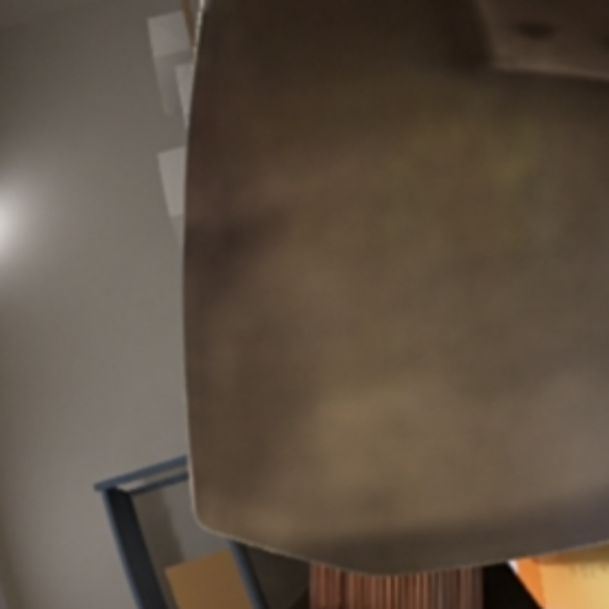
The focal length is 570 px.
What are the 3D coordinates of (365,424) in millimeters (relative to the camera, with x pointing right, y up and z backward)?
(7, -15, -70)

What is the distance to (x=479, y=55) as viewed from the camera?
98 mm

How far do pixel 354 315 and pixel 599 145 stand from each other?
5.6 centimetres

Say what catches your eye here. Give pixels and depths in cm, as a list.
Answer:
- metal tray (385, 332): 7.5 cm

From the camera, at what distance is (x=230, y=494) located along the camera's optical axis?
2.61 inches

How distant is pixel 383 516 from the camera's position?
0.214ft

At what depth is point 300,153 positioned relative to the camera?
0.284 feet

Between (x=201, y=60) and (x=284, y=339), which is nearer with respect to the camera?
(x=284, y=339)

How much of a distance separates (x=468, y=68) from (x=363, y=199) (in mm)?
37

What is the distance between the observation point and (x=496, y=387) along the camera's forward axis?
0.236 ft

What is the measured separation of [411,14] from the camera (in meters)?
0.102

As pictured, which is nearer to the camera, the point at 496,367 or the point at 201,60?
the point at 496,367

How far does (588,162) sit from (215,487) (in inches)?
3.10

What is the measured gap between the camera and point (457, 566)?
6.3cm

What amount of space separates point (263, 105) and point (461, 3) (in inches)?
1.99

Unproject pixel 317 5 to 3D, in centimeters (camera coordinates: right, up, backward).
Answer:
(0.0, 5.8, -10.2)

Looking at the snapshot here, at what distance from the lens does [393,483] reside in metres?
0.067
